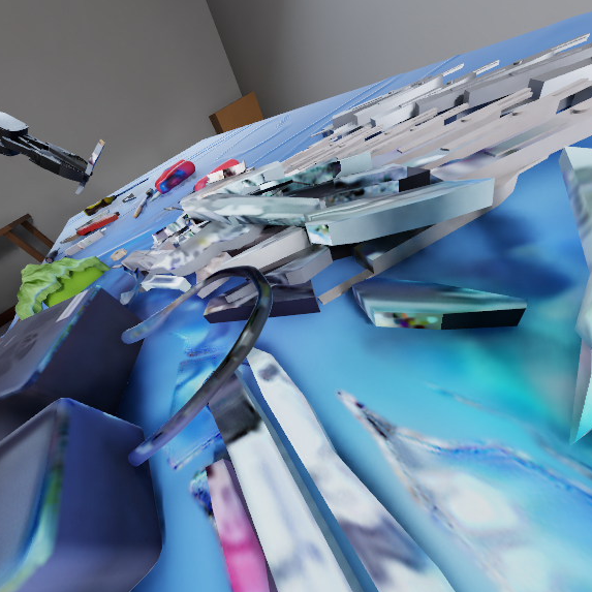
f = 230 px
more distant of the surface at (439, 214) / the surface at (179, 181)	surface at (179, 181)
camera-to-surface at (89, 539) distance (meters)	0.054
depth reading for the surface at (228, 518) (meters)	0.069
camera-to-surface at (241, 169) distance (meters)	0.275
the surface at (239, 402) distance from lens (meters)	0.089
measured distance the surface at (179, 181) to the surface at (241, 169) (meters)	0.366
